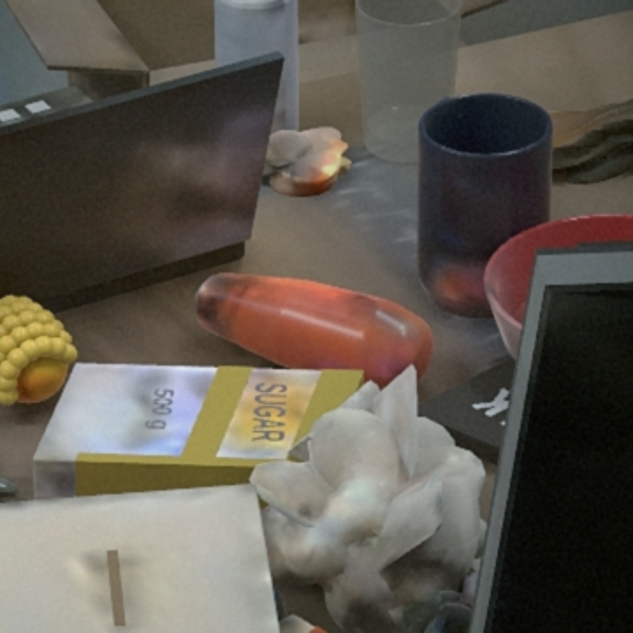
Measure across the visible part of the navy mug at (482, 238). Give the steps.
True span ~ 13.3 cm
Edges: (481, 318), (486, 93)
Span in the image = sqrt((486 - 481)**2 + (318 - 93)**2) = 225 px
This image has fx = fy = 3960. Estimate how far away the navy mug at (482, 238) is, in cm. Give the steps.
Distance from the camera = focal length * true span / span in the image = 3960 * 13.3 / 225 = 234.1 cm
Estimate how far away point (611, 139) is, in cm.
247.0
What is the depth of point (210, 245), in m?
2.379
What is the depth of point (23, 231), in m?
2.288
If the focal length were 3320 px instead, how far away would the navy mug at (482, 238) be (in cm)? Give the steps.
Distance from the camera = focal length * true span / span in the image = 3320 * 13.3 / 225 = 196.2 cm
